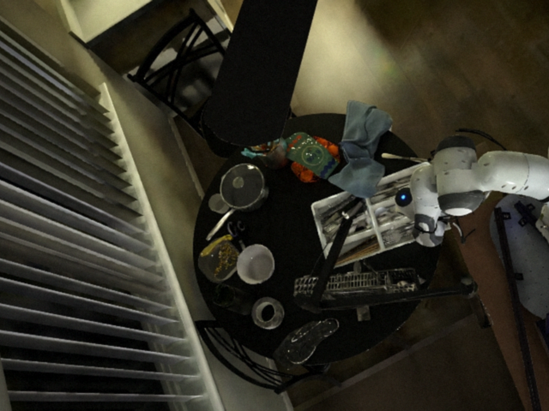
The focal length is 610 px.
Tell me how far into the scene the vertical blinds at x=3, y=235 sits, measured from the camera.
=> 5.5 feet.
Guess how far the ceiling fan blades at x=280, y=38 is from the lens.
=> 3.6 feet.
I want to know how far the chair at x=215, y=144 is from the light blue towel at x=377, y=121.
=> 3.1 feet.
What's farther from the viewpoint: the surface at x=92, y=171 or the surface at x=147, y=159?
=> The surface at x=147, y=159.
